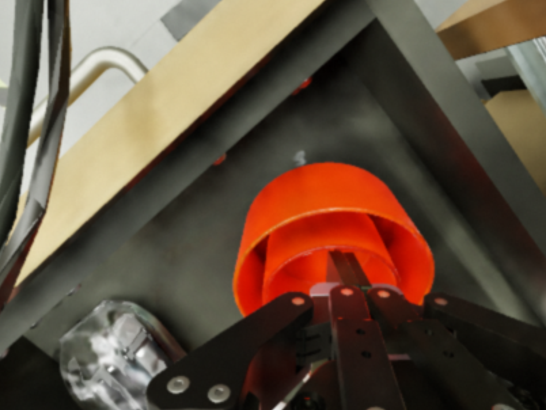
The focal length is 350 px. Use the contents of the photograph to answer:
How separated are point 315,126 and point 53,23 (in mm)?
134

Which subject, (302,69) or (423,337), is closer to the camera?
(423,337)

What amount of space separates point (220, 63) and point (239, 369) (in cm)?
8.4

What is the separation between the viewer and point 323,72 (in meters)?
0.19

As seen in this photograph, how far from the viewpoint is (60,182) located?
111 mm

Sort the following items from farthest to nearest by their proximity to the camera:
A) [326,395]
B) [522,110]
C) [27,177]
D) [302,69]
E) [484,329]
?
[27,177] → [522,110] → [302,69] → [484,329] → [326,395]

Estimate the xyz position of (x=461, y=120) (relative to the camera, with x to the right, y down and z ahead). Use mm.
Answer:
(71, -32, 129)

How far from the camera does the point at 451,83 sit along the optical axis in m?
0.12

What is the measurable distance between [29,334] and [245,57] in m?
0.22

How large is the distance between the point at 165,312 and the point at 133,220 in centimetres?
10.4

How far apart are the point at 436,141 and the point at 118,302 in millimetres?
194

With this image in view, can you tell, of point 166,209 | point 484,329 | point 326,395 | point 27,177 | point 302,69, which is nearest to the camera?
point 326,395

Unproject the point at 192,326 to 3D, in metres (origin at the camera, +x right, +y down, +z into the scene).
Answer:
(-0.051, 0.077, 0.223)

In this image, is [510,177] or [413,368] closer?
[413,368]

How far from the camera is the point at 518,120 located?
633mm

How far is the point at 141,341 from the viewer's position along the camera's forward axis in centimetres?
19.9

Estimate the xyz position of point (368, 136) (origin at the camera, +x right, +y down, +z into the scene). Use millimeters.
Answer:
(54, -39, 195)

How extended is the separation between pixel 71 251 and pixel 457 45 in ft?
0.67

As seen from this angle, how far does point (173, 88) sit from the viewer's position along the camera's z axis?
10.5cm

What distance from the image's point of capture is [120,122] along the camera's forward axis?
107mm

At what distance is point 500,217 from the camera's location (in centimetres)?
15.5

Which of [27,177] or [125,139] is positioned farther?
[27,177]

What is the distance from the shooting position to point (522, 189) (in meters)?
0.14
